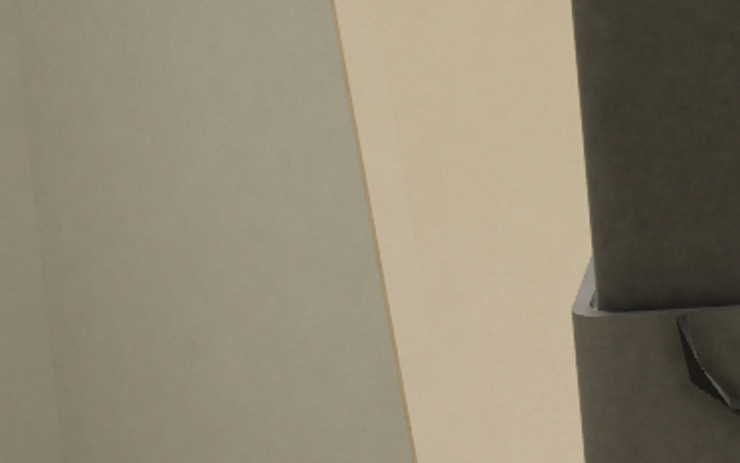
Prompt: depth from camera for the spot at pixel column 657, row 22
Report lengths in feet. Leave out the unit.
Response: 5.7

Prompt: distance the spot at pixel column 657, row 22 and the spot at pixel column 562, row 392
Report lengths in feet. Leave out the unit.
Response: 2.6

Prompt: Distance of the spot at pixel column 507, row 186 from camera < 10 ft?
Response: Yes

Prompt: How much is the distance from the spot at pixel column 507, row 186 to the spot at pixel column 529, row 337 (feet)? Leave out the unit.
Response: 0.3

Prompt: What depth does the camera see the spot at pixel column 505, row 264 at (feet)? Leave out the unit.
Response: 8.2

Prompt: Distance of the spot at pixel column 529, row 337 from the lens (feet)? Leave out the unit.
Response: 8.3

